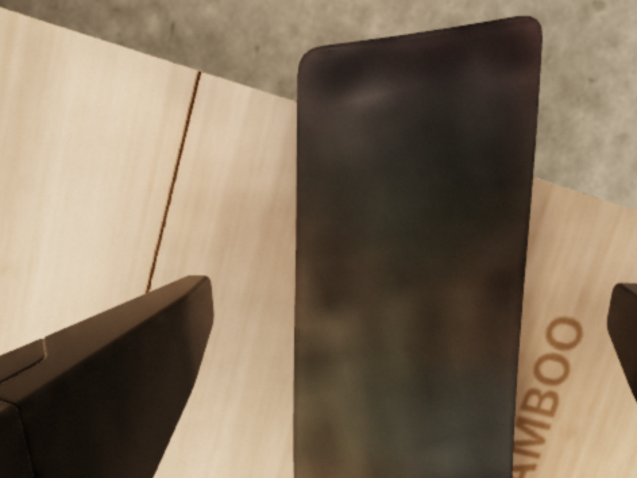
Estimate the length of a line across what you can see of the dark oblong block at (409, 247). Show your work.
True span ≈ 4.8 cm
Edges: (295, 246), (527, 249)
Span in pixels = √((527 - 295)² + (249 - 246)²) = 232 px
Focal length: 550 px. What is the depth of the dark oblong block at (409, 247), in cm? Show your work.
Depth = focal length · true span / span in pixels = 550 · 4.8 / 232 = 11.4 cm
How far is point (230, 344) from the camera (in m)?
0.145
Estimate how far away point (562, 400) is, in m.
0.147
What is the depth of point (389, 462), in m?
0.122
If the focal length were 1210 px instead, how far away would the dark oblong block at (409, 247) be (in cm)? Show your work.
Depth = focal length · true span / span in pixels = 1210 · 4.8 / 232 = 25.0 cm
